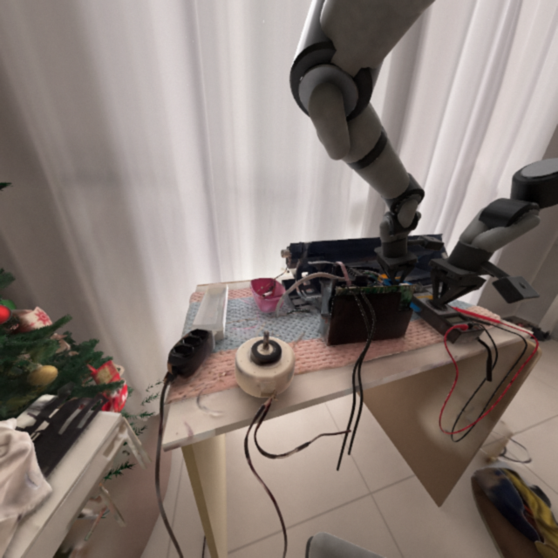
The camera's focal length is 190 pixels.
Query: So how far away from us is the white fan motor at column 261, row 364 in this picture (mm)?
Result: 263 mm
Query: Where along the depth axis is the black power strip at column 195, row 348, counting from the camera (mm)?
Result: 313 mm
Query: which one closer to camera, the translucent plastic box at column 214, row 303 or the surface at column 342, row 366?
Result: the surface at column 342, row 366
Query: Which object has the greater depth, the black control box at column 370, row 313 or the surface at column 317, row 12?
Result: the black control box at column 370, row 313
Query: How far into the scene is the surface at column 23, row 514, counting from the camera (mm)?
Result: 210 mm
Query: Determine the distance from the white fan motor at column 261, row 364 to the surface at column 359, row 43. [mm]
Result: 334 mm
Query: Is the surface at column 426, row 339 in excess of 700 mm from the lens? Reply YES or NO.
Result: NO
